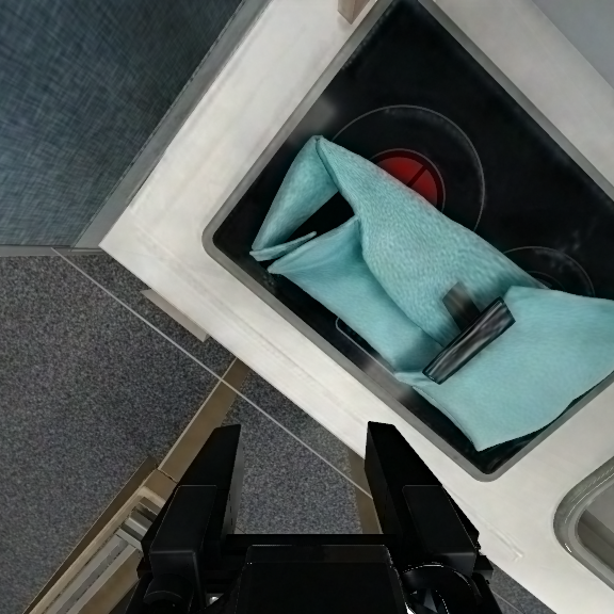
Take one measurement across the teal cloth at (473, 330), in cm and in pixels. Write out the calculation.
Actual size: about 21.0 cm
Edge pixels: (263, 223), (589, 389)
Apparent size = sqrt((589 - 263)^2 + (389 - 223)^2) = 366 px
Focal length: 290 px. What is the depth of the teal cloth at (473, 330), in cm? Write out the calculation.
Depth = focal length * actual size / apparent size = 290 * 21.0 / 366 = 16.6 cm
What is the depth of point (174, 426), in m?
0.821
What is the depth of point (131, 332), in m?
0.771
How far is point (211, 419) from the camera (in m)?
0.346
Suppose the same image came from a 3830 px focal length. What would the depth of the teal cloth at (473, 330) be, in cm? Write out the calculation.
Depth = focal length * actual size / apparent size = 3830 * 21.0 / 366 = 219.8 cm
